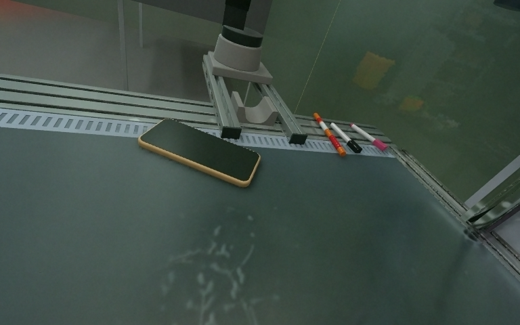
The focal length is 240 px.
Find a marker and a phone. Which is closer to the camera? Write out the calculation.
Marker: pixel (353, 144), depth ≈ 46.6 cm
Phone: pixel (200, 158), depth ≈ 31.2 cm
Compare the depths: 31.2 < 46.6
Closer to the camera: phone
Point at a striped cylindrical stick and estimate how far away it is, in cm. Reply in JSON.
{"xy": [318, 118], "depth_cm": 51.9}
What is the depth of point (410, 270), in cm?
28.2
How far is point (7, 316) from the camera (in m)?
0.157
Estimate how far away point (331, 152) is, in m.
0.443
